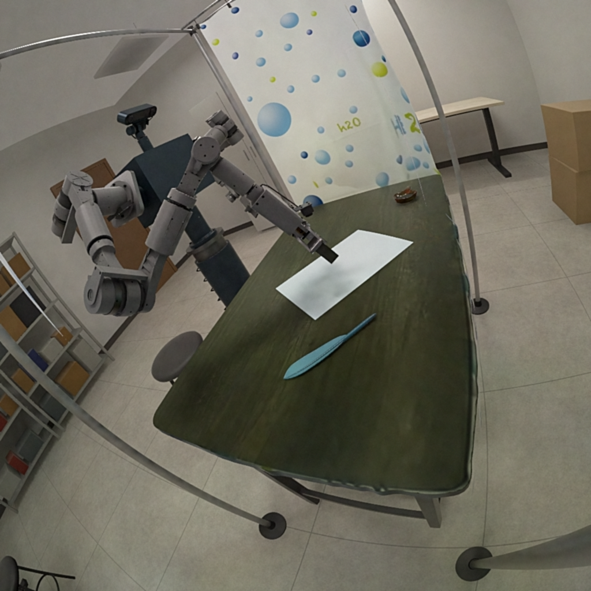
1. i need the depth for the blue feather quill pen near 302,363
The blue feather quill pen near 302,363 sits about 501 mm away.
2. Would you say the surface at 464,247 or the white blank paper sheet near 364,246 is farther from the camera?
the surface at 464,247
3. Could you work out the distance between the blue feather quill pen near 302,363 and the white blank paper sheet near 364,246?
Somewhere around 369 mm.
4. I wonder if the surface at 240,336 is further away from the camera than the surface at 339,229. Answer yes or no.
no
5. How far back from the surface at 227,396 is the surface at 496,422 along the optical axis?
319 mm more distance.
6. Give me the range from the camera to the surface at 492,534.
I'd estimate 549 mm.
